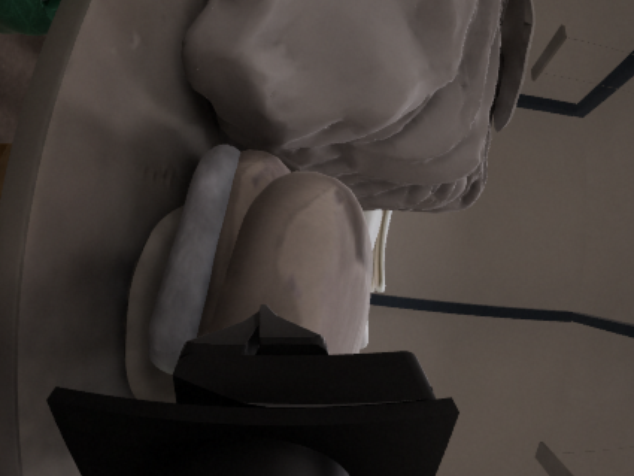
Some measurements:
The foam insert near <188, 290> vs the point at <297, 238>, which is nearer the lens?
point at <297, 238>
How far is the point at <185, 96> to the foam insert near <188, 290> (cm)? Round it. Just the number.
18
What's the depth of the point at <45, 242> in this frame (cm)? Round it. Just the number.
19
Camera-to-point at <185, 96> range (cm)? Round it. Just the number.
33
is the point at <129, 248> further away than 60 centimetres from cam
Answer yes or no.
no
What distance separates the point at <90, 196> from the camera (cm)? Round it. Just the number.
23
depth of the point at <436, 26>
Give it in cm. Round it. Just the number.
35
